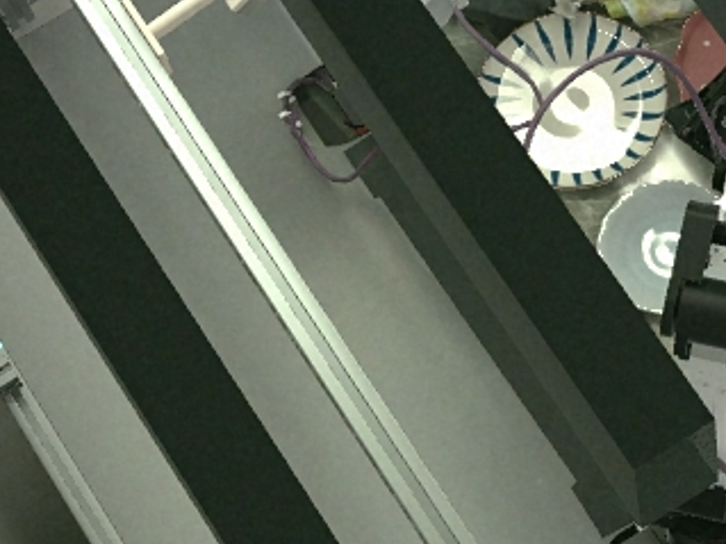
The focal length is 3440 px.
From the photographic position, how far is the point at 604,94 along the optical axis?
11.868 ft

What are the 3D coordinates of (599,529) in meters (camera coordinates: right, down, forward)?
(0.238, 0.259, 3.448)

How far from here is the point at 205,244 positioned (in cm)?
361.1

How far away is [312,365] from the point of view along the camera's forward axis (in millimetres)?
2513

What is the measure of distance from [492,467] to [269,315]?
289 millimetres

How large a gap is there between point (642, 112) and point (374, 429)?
1.18m

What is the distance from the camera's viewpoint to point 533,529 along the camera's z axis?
3457 millimetres

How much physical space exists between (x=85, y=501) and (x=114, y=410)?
0.325 ft

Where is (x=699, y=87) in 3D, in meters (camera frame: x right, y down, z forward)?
(0.354, -0.194, 3.606)

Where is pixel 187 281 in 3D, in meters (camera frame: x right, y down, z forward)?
(-0.183, 0.010, 3.599)

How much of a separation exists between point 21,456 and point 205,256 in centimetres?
84.4

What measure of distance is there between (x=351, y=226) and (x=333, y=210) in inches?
1.06

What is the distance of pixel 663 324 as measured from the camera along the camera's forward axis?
310.9 cm

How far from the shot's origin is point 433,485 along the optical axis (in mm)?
2468

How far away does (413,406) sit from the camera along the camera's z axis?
3519 mm

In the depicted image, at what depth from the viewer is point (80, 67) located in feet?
12.15

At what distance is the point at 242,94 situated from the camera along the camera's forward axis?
366.9 centimetres

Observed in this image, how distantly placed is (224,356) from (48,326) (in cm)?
19.0
